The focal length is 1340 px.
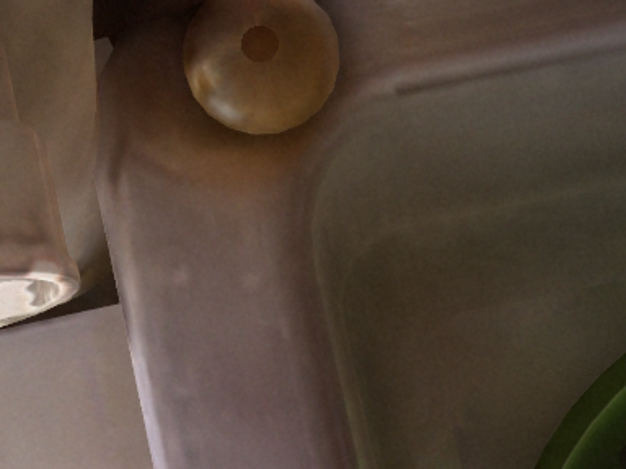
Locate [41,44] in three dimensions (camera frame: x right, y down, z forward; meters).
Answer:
(-0.042, -0.029, 0.207)

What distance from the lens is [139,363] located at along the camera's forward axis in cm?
28.8

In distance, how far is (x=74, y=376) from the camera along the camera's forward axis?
0.336 m

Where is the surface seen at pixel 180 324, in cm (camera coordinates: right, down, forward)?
(-2.9, 1.9, 28.8)

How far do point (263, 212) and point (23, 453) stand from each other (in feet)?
0.311

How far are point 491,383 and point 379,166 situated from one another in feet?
0.408

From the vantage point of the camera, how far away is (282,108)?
0.285 metres

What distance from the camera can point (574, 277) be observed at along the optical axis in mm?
441

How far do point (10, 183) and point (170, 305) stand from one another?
0.120 metres

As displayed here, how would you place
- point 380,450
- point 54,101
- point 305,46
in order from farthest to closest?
point 380,450
point 305,46
point 54,101

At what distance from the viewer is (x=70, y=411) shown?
0.335 metres

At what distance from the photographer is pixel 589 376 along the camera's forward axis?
43.7cm

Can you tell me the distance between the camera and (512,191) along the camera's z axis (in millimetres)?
402

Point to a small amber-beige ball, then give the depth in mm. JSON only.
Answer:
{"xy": [225, 48], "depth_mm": 284}

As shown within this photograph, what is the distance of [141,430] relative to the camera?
0.334 meters

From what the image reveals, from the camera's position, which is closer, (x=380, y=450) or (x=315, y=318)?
(x=315, y=318)

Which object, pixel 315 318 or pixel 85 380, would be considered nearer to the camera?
pixel 315 318

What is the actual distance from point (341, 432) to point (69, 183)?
78 millimetres
